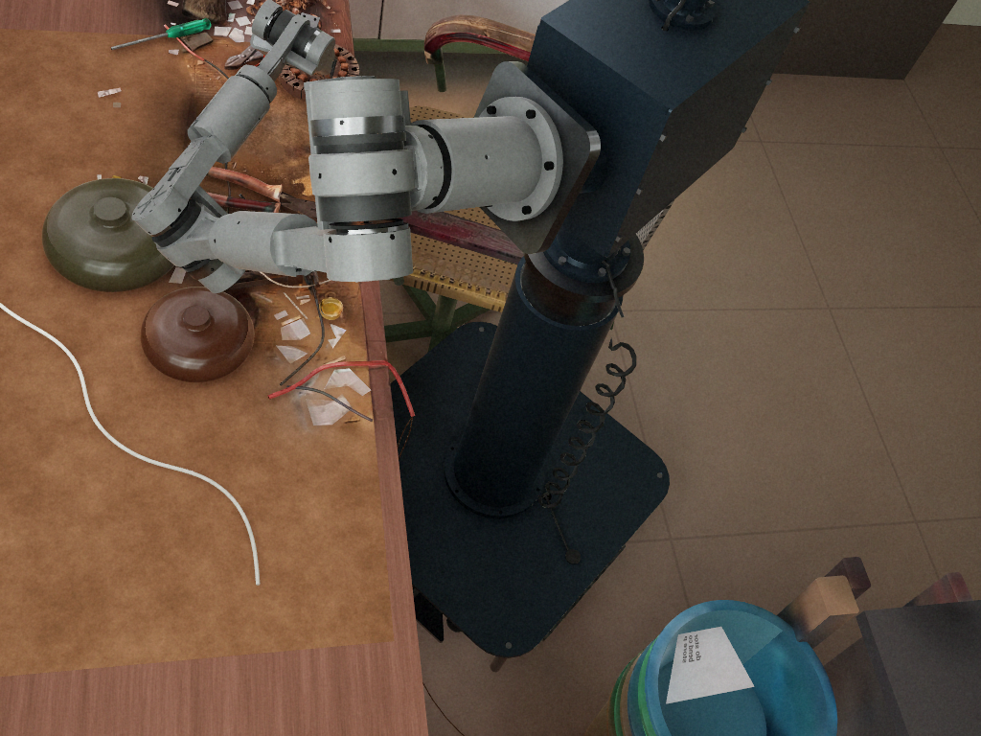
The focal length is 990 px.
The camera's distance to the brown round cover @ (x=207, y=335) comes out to 1.2 meters.
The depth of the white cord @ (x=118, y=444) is 1.2 meters.
